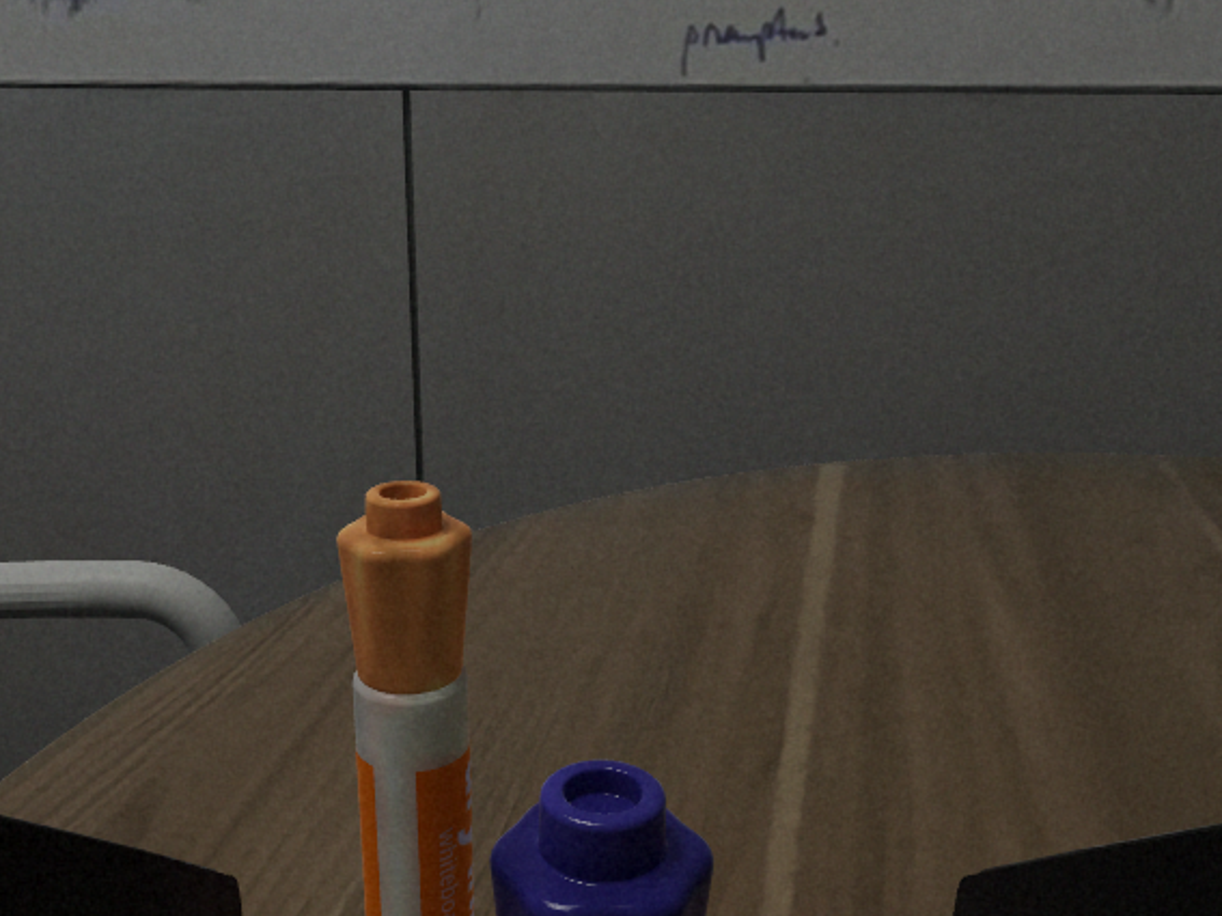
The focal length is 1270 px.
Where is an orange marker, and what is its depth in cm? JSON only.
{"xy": [417, 835], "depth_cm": 19.3}
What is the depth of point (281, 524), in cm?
127.9
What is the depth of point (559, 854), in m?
0.11
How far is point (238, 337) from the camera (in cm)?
122.5
